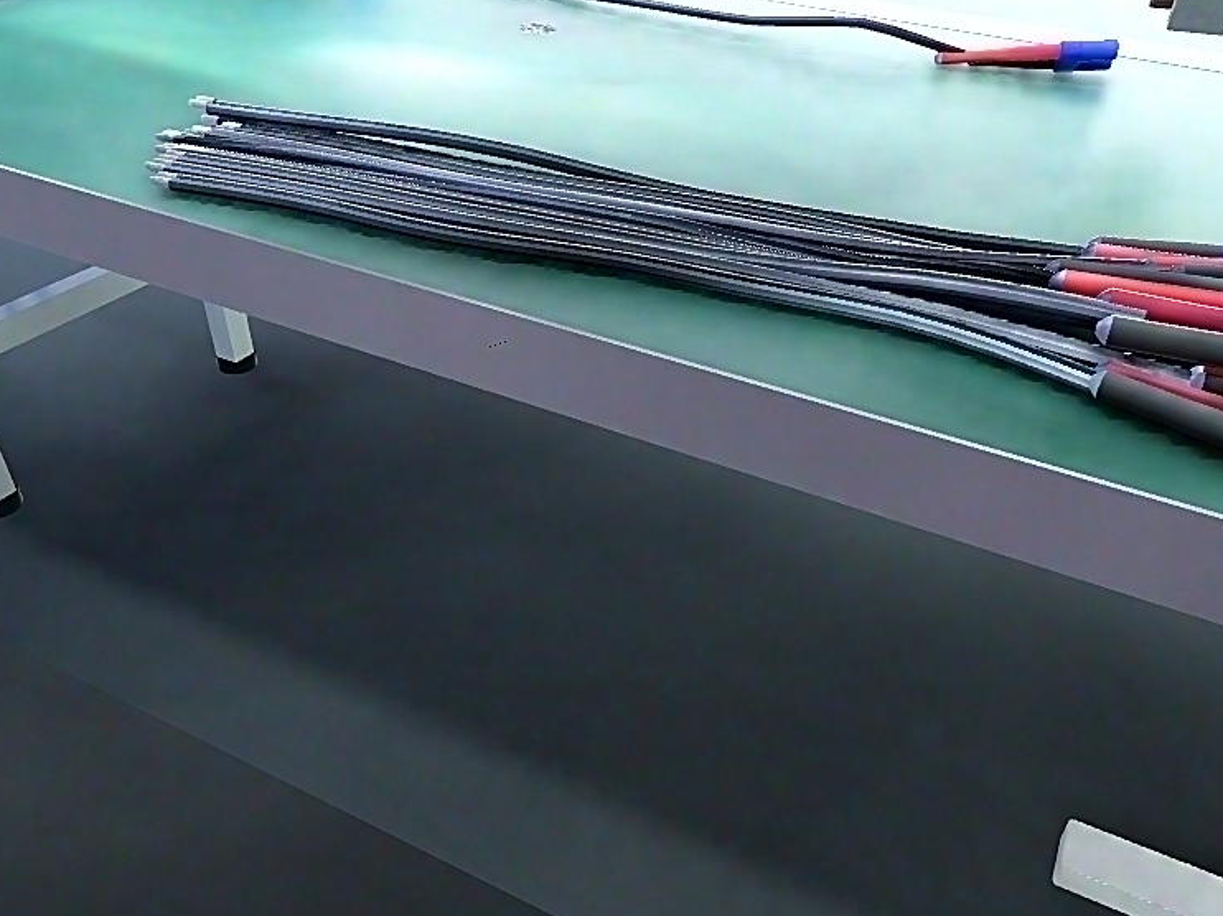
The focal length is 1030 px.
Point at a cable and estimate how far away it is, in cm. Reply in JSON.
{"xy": [330, 208], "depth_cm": 29.1}
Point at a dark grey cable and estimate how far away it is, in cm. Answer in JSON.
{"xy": [821, 254], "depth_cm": 28.4}
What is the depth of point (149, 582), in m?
1.25
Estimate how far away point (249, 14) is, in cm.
47.9
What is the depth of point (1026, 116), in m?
0.41
